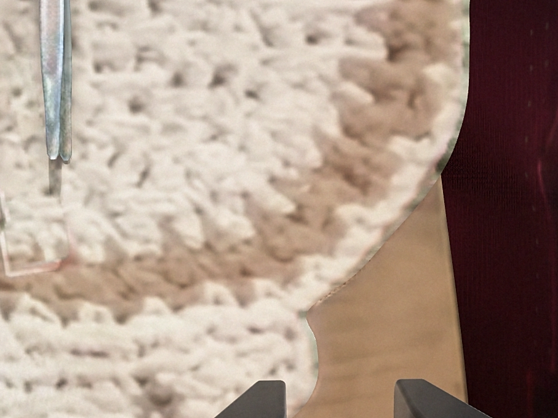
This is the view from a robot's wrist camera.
Question: I want to know how far the silver tweezers at (56, 123) is from the camera. In meters, please.
Answer: Along the camera's viewing axis, the silver tweezers at (56, 123) is 0.201 meters out.

Question: how should u move the fingers to reach the spot at pixel (248, 185) (side, height, depth)
In meters, please.
Answer: To land the fingertips on the spot at pixel (248, 185), translate the gripper 0.019 meters to the left, 0.011 meters up and 0.111 meters forward.

Question: Which way to the silver tweezers at (56, 123) from the tool tip, left or right?
Answer: In this image, the silver tweezers at (56, 123) sits on the gripper's left.

Question: How far is the spot at pixel (476, 372) beyond where the jaws currently end, along the gripper axis in meters?
Answer: In the gripper's forward direction, the gap from the tips to the spot at pixel (476, 372) measures 0.291 meters.

Question: Tell me the sideways distance I'd have to cover to line up with the spot at pixel (476, 372). In meters, please.
Answer: Taken left-right from the claw, the spot at pixel (476, 372) is located 0.101 meters to the right.

